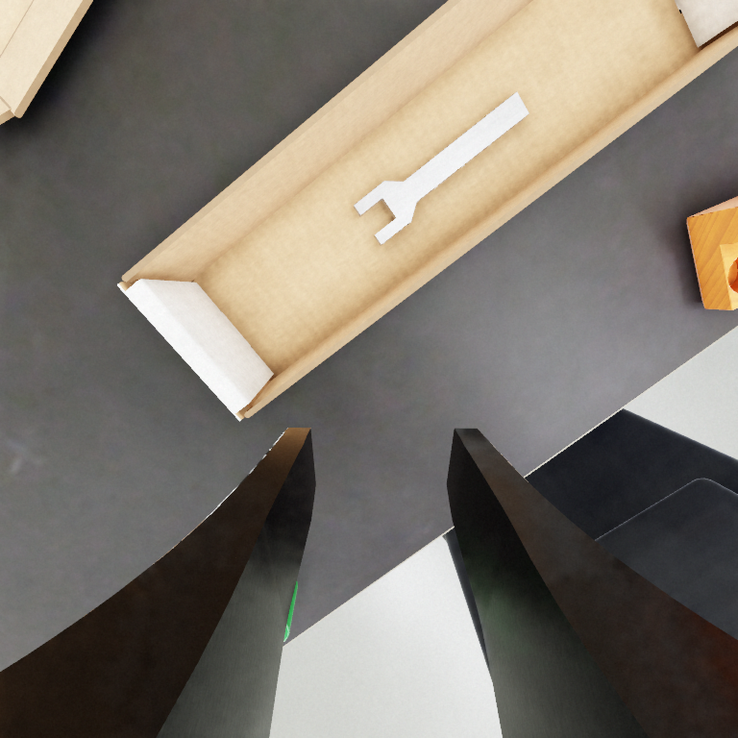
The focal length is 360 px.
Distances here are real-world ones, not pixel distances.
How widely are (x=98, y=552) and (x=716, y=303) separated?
1.193ft

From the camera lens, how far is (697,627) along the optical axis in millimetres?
42

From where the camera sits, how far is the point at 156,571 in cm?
5.0

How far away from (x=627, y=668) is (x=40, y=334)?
0.25 m

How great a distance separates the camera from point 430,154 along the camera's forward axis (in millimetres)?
169

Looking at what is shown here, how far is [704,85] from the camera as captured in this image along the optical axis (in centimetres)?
17.1

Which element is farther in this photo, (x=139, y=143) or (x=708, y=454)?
(x=708, y=454)

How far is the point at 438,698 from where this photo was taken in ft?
4.56

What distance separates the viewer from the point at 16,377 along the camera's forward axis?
185 mm

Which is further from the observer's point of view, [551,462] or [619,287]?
[551,462]

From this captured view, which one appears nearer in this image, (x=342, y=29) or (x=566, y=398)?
(x=342, y=29)

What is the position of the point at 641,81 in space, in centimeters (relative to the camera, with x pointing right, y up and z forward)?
(12.7, 13.4, 16.7)

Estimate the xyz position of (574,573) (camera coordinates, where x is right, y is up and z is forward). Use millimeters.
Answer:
(29, -29, 50)

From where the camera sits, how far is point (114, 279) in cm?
17.8

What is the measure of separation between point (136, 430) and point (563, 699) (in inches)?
8.37

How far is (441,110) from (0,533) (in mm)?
325

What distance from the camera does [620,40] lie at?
163 millimetres
